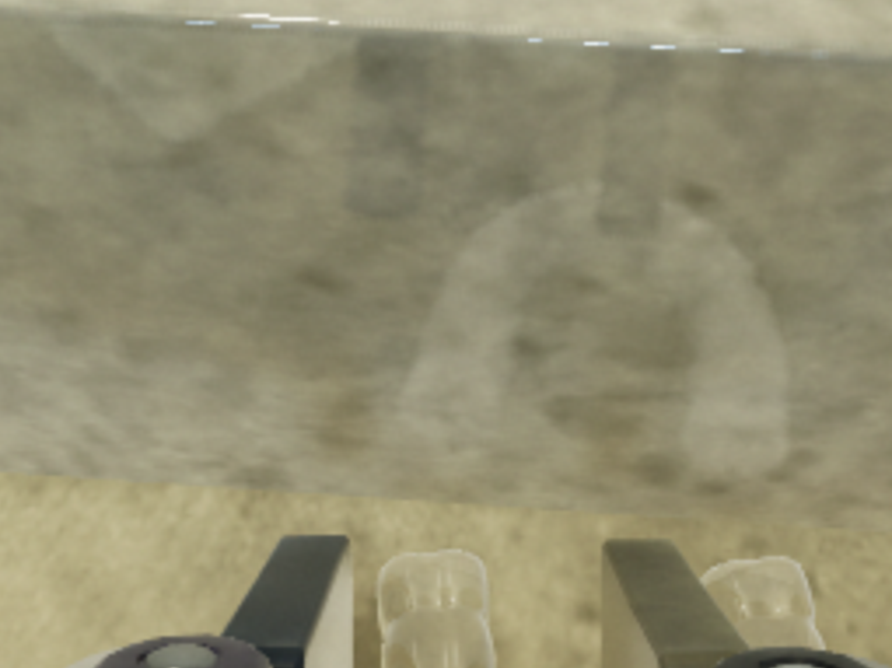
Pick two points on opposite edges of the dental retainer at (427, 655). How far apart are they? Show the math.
True size ≈ 1.3 cm
Edge pixels: (381, 658), (492, 652)
Apparent size = √((492 - 381)² + (658 - 652)²) = 111 px
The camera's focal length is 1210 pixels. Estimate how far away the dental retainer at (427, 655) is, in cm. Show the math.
Depth = focal length × true size / apparent size = 1210 × 1.3 / 111 = 14.2 cm
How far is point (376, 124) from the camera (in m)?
0.112
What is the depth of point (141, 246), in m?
0.127
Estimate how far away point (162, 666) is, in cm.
7.6
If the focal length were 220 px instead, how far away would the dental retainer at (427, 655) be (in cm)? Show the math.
Depth = focal length × true size / apparent size = 220 × 1.3 / 111 = 2.6 cm
